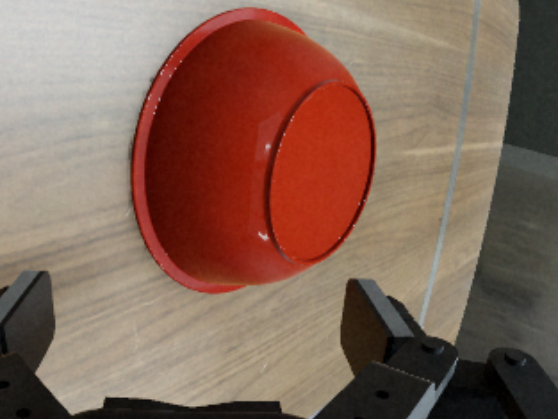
Looking through the camera, the spot at <4, 13> is about 16.3 cm away.
The depth of the bowl located at <239, 163> is 22.0 cm.
In this image, the spot at <139, 115> is behind the spot at <410, 366> by roughly 12.6 cm.
From the viewpoint of this photo, the spot at <541, 73> is 165.6 cm away.
From where the picture was taken, the spot at <73, 377> is about 22.9 cm away.
The camera's distance to the spot at <393, 238> is greater than its distance to the spot at <204, 177> by 26.2 cm.
Measured in 3D, the distance from the bowl located at <239, 163> to the spot at <73, 377> is 13.1 cm.
